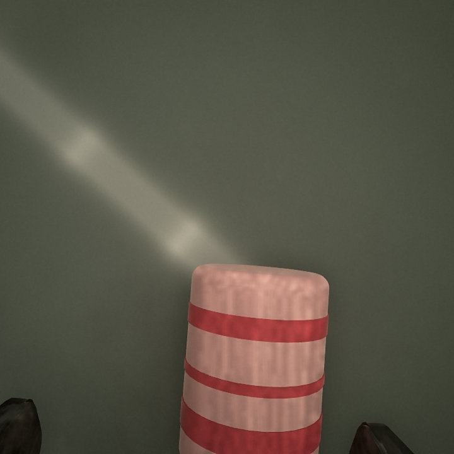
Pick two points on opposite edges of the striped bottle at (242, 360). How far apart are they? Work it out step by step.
Actual span ≈ 3.0 cm
Edges: (184, 357), (324, 366)
Span in pixels = sqrt((324 - 184)^2 + (366 - 357)^2) = 140 px
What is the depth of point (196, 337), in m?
0.086
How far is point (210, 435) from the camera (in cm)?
8.0
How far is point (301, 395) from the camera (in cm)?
8.0
